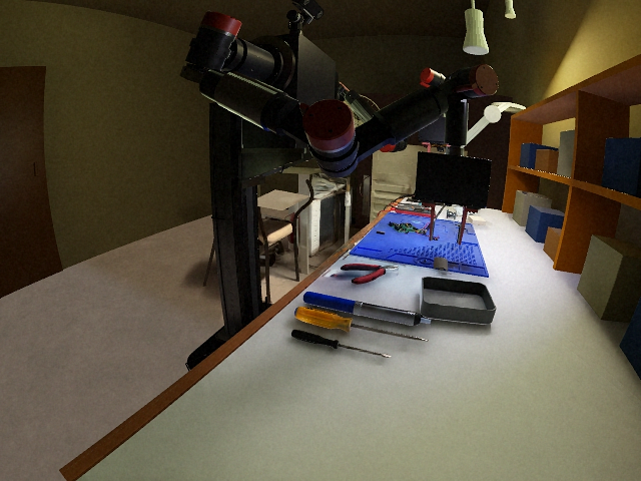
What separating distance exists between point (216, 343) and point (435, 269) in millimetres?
896

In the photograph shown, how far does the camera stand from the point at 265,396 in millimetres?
256

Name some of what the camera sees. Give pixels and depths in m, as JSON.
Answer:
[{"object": "red pliers", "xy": [376, 274], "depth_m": 0.508}, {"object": "yellow screwdriver", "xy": [303, 315], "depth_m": 0.373}, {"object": "black handled small screwdriver", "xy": [306, 338], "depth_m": 0.338}]

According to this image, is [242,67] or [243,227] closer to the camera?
[242,67]

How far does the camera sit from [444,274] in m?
0.537

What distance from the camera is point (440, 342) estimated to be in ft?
1.112

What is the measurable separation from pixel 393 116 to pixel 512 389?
1.278 feet

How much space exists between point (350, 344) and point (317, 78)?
710 mm

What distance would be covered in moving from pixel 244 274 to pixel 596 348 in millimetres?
1042

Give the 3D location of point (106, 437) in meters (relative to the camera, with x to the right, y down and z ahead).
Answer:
(-0.186, 0.171, 0.171)

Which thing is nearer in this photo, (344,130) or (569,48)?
(344,130)

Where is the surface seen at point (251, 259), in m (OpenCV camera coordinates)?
(-0.254, 0.069, 1.080)

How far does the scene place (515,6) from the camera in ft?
3.958

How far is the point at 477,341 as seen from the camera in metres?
0.335

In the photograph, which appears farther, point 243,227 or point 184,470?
point 243,227

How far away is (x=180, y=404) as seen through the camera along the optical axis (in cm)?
23.1

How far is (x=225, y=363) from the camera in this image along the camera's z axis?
297 millimetres

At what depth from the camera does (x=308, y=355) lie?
319 mm
